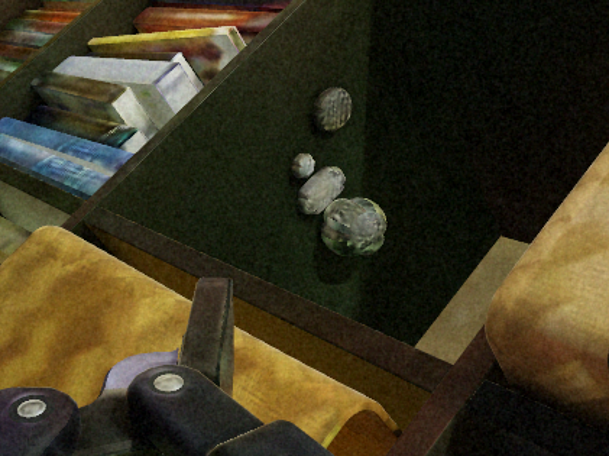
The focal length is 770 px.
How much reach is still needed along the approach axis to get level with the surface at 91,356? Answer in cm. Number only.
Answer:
20.6
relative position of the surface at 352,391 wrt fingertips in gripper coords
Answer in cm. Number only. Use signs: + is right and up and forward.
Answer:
-0.5, -10.1, 11.9
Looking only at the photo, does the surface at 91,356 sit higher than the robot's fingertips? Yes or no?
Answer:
No.
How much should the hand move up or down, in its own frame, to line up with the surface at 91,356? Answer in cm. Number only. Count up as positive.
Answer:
-13.3
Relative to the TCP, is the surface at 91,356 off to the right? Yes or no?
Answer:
No.
